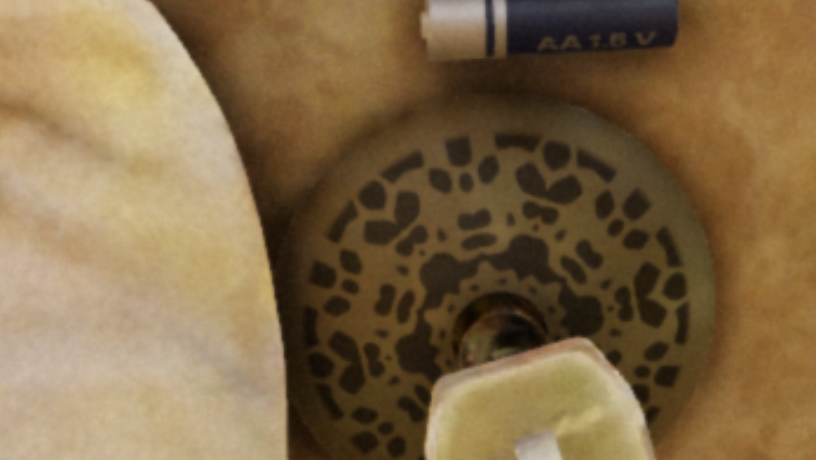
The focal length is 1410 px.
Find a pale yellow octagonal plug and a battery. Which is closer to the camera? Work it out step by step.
Pale yellow octagonal plug: at (507, 454), depth ≈ 21.8 cm
Battery: at (526, 31), depth ≈ 27.5 cm
Depths: 21.8 < 27.5
Answer: pale yellow octagonal plug
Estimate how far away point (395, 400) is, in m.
0.30
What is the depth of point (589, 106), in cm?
29.4
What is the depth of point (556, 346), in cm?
21.3
